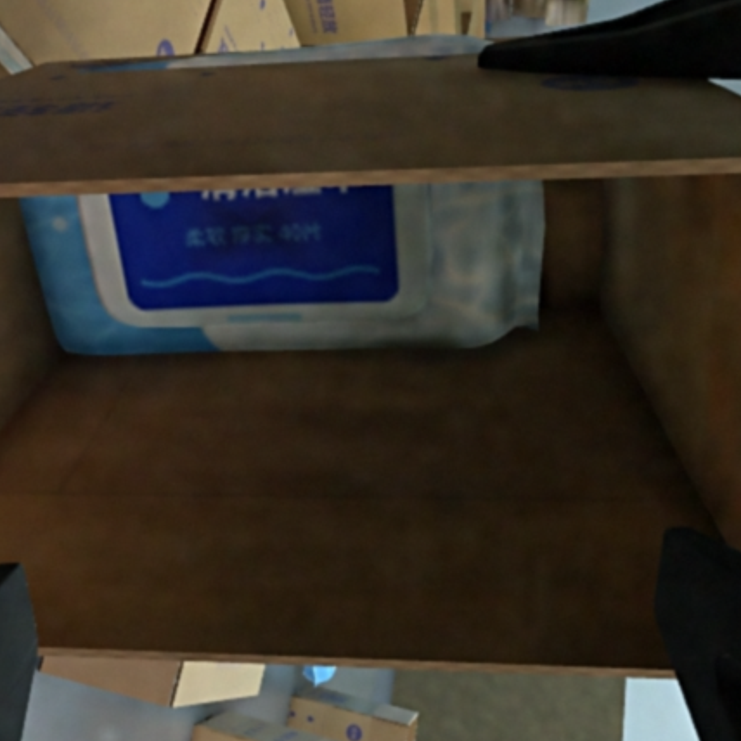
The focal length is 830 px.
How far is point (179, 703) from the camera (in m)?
0.481
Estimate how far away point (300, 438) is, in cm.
20.8
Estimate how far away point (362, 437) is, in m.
0.207
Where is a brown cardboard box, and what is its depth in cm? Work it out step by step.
Location: (378, 530)
Opposite edges: (254, 662), (276, 62)
Span in pixels = √((276 − 254)² + (662 − 62)²) = 600 px
Real span ≈ 12.6 cm
Distance from the camera = focal length × real span / span in pixels = 830 × 12.6 / 600 = 17.4 cm
